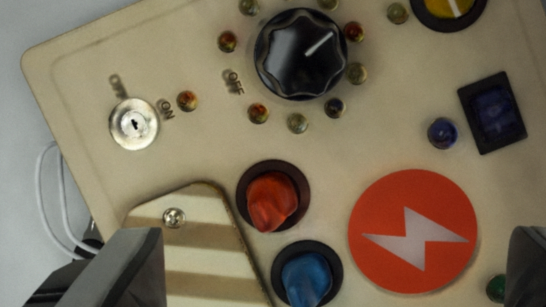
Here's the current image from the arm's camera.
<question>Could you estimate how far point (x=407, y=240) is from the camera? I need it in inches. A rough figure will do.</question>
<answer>around 8 in</answer>
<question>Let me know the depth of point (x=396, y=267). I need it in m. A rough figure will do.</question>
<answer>around 0.22 m</answer>
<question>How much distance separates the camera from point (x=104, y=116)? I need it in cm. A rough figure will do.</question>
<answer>around 21 cm</answer>
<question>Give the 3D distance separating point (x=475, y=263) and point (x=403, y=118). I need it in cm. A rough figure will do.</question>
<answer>around 5 cm</answer>
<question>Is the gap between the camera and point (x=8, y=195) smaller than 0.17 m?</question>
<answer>no</answer>
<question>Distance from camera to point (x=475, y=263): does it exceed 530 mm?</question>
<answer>no</answer>
